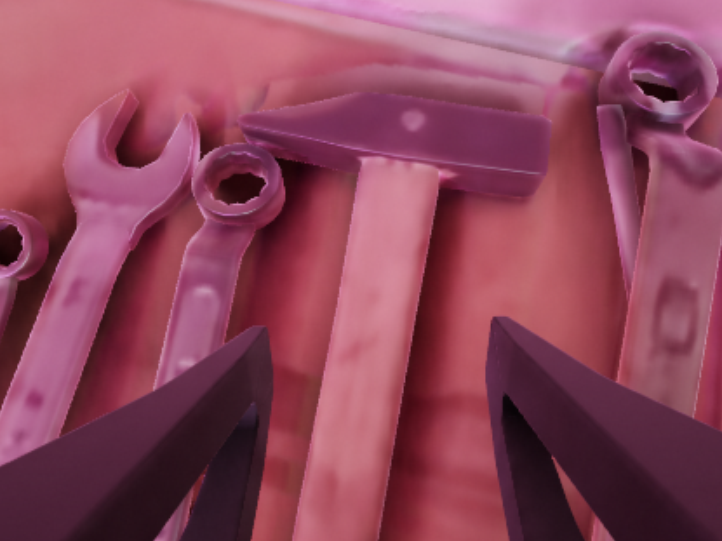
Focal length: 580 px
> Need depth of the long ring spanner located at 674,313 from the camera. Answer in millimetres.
Close to 127 mm.
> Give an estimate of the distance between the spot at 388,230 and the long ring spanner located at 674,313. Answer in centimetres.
They're about 7.1 cm apart.
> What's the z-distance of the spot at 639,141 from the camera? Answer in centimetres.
The spot at 639,141 sits about 15.0 cm away.
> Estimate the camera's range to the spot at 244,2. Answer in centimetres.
Roughly 19.3 cm from the viewpoint.
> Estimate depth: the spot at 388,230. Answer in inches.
6.1 in or so.
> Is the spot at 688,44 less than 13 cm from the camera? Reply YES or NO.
NO.
